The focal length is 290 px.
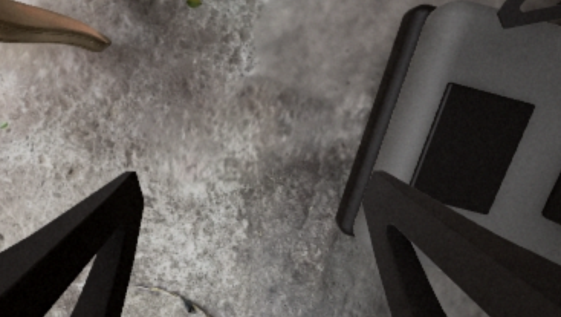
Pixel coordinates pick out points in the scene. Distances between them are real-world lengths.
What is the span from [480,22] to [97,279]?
60.3 cm

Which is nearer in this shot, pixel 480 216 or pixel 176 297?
pixel 480 216

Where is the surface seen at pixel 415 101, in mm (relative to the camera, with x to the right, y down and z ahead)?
(215, -103, 529)

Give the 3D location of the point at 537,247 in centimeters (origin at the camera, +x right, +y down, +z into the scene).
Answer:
(44.3, 15.1, 61.6)

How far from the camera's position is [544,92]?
0.539 metres

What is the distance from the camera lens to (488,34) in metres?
0.500

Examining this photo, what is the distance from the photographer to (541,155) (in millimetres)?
569

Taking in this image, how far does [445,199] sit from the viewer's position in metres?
0.557

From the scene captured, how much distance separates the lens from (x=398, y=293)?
8.0cm

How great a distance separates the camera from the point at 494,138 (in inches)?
21.26

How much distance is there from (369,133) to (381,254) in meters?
0.567

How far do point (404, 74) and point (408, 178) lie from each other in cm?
20.0

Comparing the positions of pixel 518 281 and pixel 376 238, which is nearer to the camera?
pixel 518 281

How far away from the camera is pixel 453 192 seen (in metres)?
0.555

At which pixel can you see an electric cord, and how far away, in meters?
(191, 307), 0.757 meters

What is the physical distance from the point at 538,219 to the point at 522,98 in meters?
0.223

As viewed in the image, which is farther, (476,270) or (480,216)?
(480,216)

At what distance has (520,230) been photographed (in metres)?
0.602
